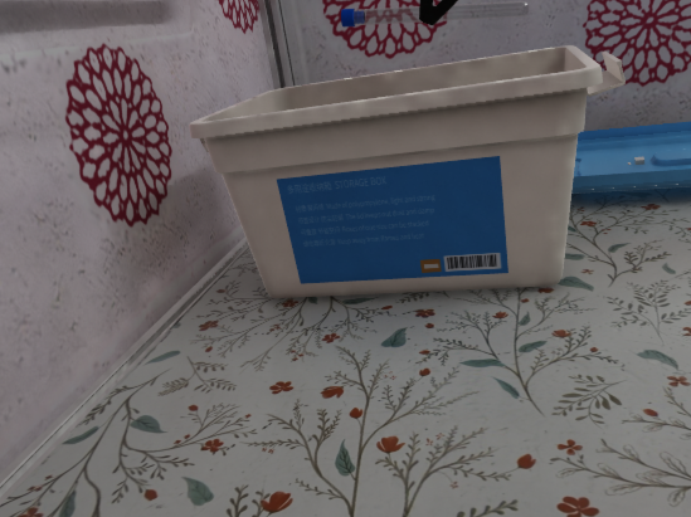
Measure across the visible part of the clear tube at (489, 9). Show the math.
True size ≈ 6.9 cm
Edges: (445, 12), (529, 8)
Apparent size = √((529 - 445)² + (12 - 8)²) = 84 px
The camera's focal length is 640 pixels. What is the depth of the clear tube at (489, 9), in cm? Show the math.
Depth = focal length · true size / apparent size = 640 · 6.9 / 84 = 52.6 cm
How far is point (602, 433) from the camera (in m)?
0.35
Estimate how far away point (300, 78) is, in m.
1.03
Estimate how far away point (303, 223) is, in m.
0.56
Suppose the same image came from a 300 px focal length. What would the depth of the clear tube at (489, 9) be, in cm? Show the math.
Depth = focal length · true size / apparent size = 300 · 6.9 / 84 = 24.6 cm
